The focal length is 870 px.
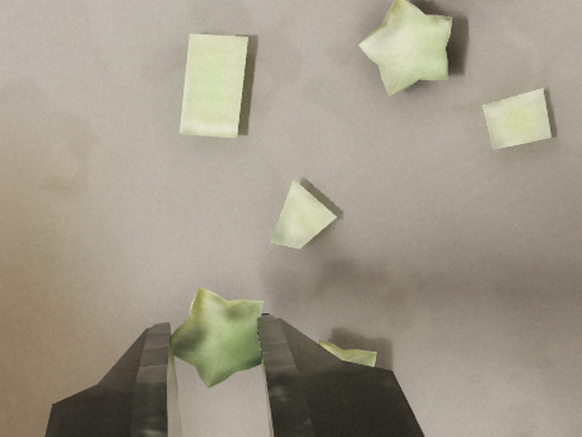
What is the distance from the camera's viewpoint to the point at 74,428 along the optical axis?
0.306 ft

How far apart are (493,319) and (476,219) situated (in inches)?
0.75

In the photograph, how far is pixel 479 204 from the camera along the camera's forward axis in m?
0.161

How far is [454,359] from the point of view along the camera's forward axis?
167mm

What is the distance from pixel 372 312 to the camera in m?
0.163

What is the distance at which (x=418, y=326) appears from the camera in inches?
6.48

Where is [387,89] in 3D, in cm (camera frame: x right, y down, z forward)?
(1.6, -2.2, 15.0)

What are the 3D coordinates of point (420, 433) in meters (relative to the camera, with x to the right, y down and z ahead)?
(0.013, 0.021, 0.090)

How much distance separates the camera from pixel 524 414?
17.1cm

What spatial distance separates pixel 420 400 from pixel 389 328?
0.016 metres

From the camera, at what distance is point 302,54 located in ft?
0.498

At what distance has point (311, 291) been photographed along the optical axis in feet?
0.528

